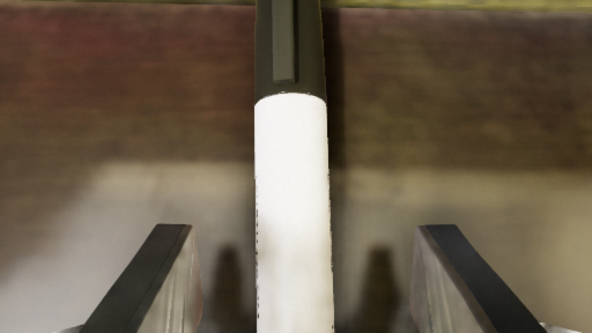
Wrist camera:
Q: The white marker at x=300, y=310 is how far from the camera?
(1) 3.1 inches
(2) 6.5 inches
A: (1) 3.1 inches
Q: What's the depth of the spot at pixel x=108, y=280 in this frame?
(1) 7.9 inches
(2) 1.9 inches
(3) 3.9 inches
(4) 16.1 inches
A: (3) 3.9 inches
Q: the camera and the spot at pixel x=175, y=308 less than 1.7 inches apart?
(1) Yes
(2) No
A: (2) No
